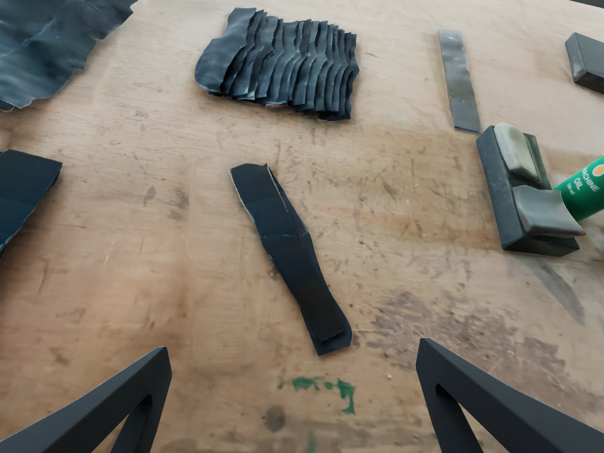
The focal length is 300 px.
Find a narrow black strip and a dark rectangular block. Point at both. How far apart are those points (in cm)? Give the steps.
Narrow black strip: at (302, 288), depth: about 27.5 cm
Dark rectangular block: at (509, 230), depth: about 33.7 cm
Difference across the image: about 23.8 cm
Depth difference = 33.7 - 27.5 = 6.2 cm
Total distance = sqrt(difference across the image^2 + depth difference^2) = sqrt(23.8^2 + 6.2^2) = 24.6 cm
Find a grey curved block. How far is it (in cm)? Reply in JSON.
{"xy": [538, 213], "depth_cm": 32.5}
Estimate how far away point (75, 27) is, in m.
0.366
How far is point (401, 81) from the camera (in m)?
0.467
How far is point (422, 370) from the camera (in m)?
0.104
